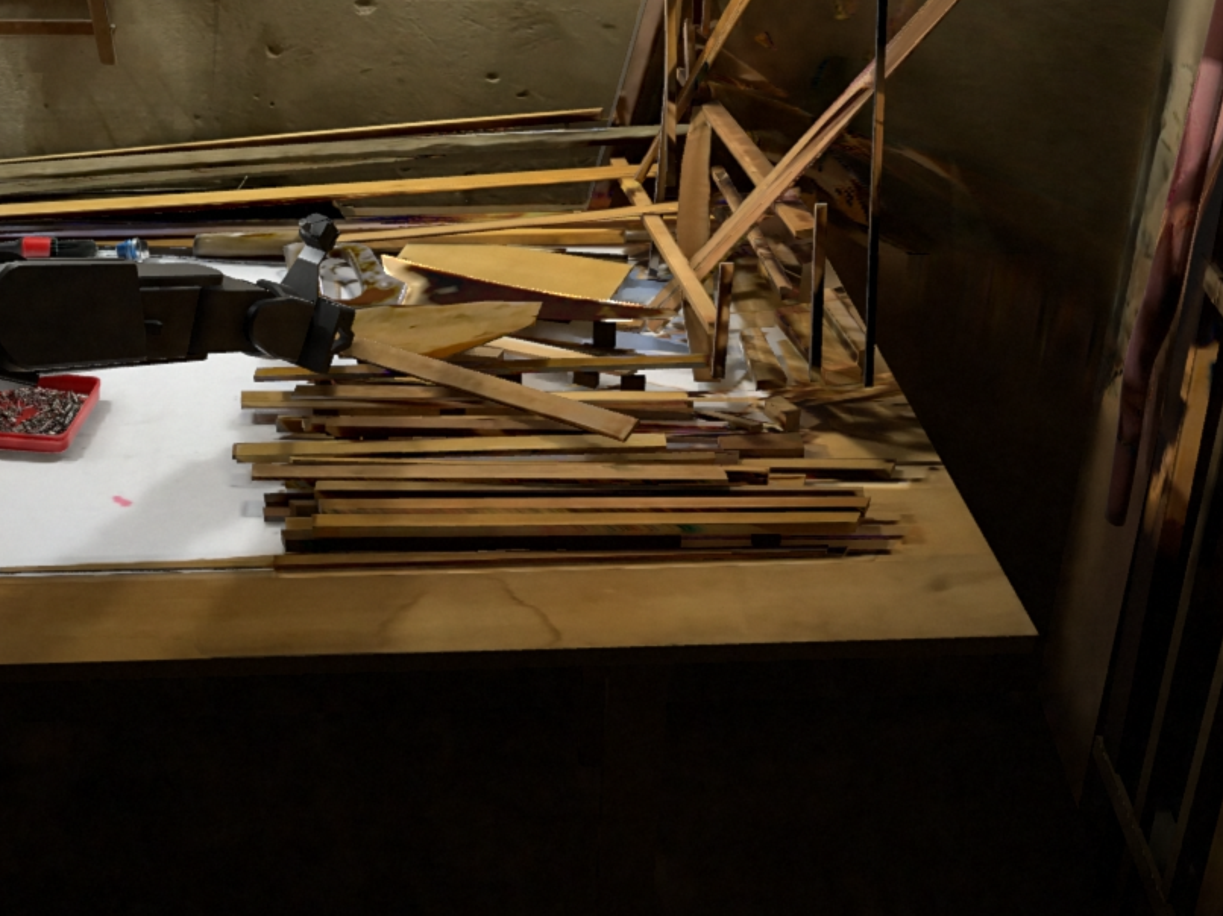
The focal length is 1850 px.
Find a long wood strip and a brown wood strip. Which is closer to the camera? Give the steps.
Long wood strip: pixel (475, 384), depth: about 172.6 cm
Brown wood strip: pixel (392, 522), depth: about 156.3 cm
Depths: 156.3 < 172.6
Answer: brown wood strip
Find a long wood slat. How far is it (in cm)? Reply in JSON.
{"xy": [176, 199], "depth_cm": 208.1}
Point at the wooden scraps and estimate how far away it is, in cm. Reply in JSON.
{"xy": [835, 364], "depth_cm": 183.1}
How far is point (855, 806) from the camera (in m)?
2.414
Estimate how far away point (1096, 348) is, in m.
2.360
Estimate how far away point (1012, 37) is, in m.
2.153
